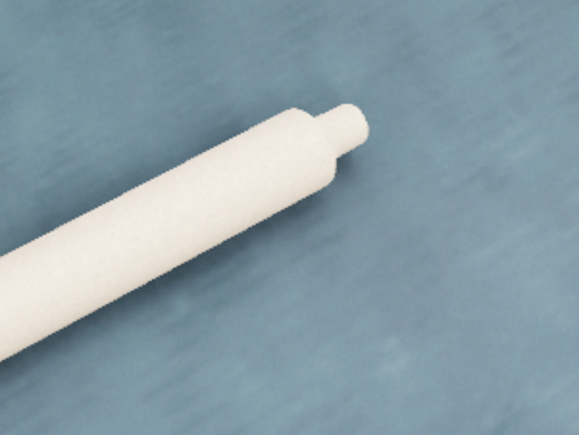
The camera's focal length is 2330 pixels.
Question: Judging from the image, how far is the spot at pixel x=164, y=253 from the cream stick seen at x=102, y=237? [inches] Just the number.
Answer: 0.3

Question: What's the range from the camera to the spot at pixel x=137, y=281? [inches] Just the number.
Answer: 11.2

Question: Judging from the image, how far is the spot at pixel x=100, y=253 from the spot at pixel x=137, y=281? [inches] Just the number.
Answer: 0.3

